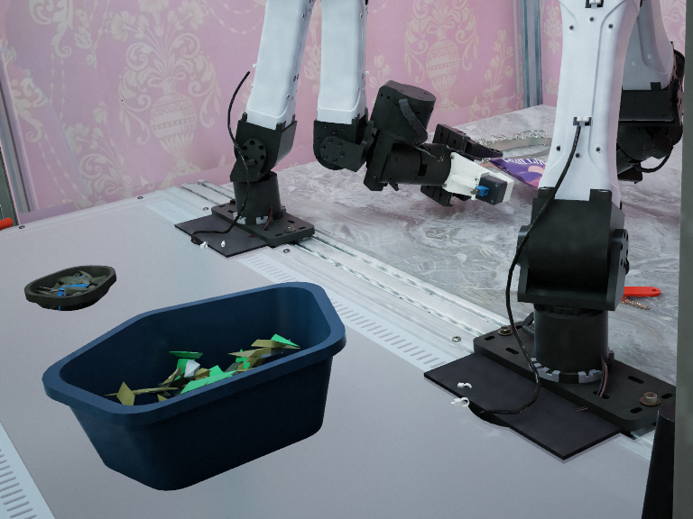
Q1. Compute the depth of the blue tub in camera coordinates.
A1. roughly 720 millimeters

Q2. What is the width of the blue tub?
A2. roughly 221 millimeters

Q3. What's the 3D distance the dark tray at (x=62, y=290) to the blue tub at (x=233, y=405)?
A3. roughly 479 millimeters

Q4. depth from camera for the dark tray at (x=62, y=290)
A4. roughly 1121 millimeters

